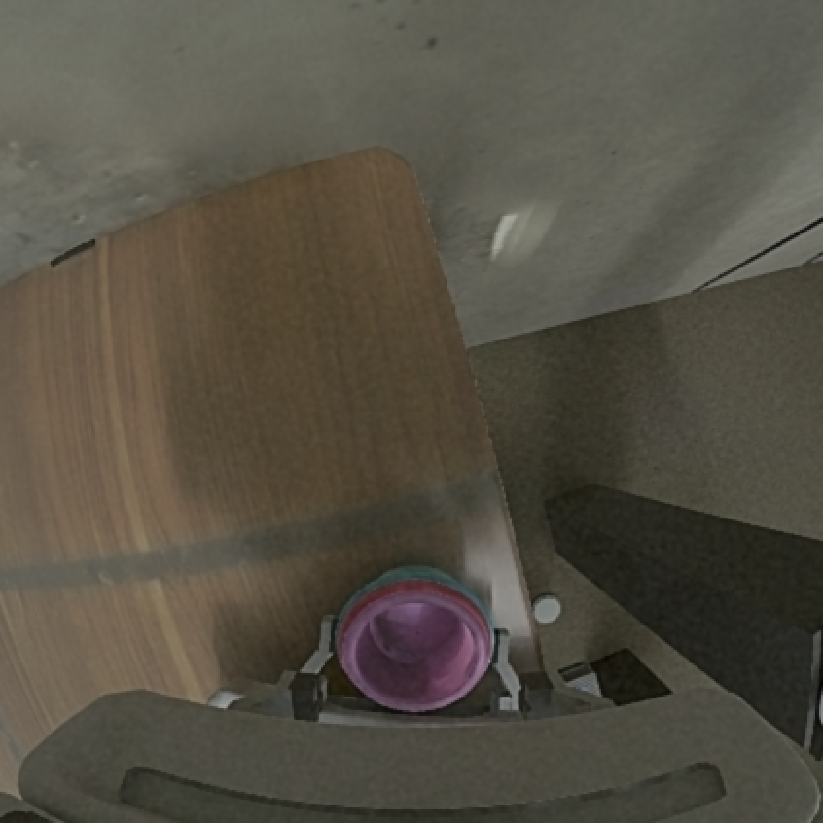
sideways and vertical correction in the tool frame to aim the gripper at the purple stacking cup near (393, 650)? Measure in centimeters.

1.4 centimeters left; 1.5 centimeters down

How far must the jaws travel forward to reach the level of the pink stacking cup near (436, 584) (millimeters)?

31 millimeters

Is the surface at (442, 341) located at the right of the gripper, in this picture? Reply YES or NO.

YES

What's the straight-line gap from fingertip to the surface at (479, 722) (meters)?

0.053 meters

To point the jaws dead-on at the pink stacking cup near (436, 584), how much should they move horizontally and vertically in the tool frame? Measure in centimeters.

0.7 centimeters right; 3.7 centimeters up

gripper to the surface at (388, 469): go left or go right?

left

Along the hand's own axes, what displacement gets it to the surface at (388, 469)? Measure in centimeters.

1.7 centimeters left; 8.5 centimeters up; 8.1 centimeters forward

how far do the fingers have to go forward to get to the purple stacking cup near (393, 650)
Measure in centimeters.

6.7 centimeters

